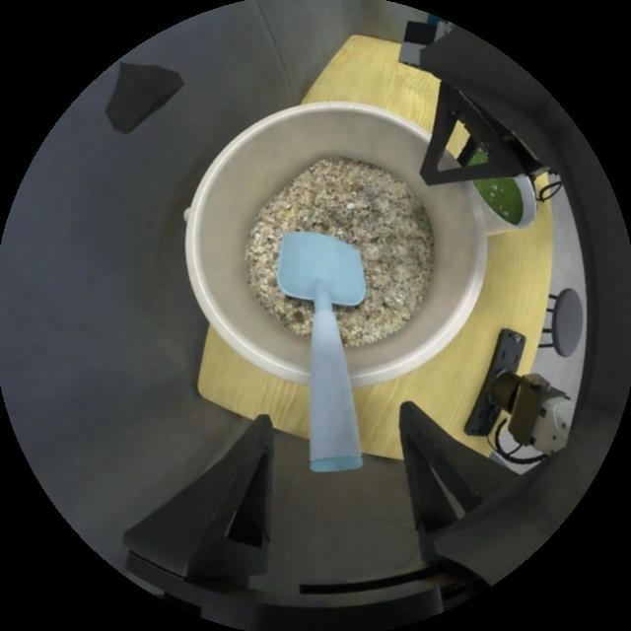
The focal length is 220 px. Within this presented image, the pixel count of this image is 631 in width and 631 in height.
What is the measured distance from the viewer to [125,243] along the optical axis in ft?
0.478

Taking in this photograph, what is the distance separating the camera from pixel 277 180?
0.204 m

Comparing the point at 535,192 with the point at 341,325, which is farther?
the point at 535,192

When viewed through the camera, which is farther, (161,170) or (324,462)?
(161,170)

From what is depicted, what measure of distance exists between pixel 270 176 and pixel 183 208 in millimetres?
109

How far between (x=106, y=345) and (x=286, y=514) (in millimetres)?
247

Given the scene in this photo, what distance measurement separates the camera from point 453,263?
6.04 inches

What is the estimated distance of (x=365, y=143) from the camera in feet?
0.531

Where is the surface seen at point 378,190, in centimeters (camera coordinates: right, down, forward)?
(6.1, -12.1, 18.7)

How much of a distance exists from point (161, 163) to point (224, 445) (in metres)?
0.341

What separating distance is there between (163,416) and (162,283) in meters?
0.185

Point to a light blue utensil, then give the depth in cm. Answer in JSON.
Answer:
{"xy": [337, 442], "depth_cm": 8.6}

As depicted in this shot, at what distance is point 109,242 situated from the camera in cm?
12.7

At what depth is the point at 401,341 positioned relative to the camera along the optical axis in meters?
0.156

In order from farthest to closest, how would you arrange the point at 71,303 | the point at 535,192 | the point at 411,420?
the point at 535,192
the point at 71,303
the point at 411,420

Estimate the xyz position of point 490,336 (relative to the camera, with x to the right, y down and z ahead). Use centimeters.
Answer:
(29.5, 3.6, 29.4)

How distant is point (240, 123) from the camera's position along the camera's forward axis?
203 millimetres

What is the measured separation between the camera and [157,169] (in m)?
0.142
